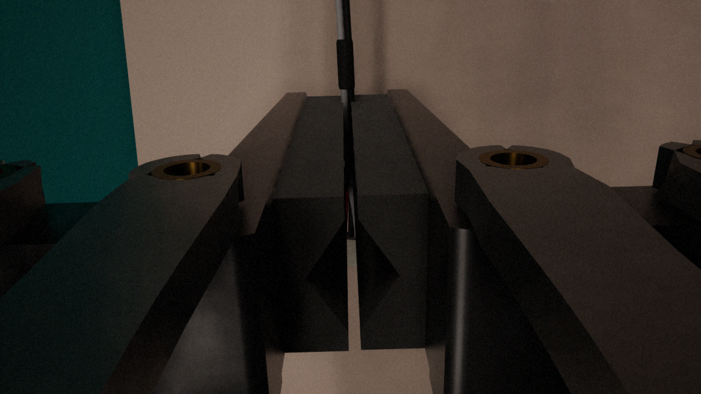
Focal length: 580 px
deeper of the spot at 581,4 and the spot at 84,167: spot at 84,167
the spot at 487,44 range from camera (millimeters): 138
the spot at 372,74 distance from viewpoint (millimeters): 146
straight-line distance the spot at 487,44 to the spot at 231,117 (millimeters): 70
